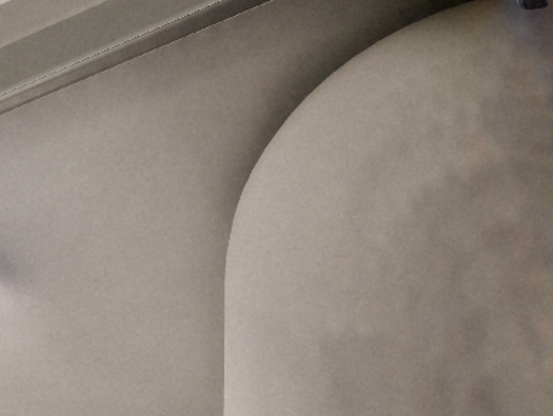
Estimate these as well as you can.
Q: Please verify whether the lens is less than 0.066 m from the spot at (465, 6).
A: No.
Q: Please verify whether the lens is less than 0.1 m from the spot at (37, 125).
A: No.
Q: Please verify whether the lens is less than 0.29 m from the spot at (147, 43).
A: Yes.
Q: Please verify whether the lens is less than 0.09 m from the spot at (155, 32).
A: No.
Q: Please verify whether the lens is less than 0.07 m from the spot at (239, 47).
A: No.
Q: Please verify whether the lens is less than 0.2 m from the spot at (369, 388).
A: Yes.
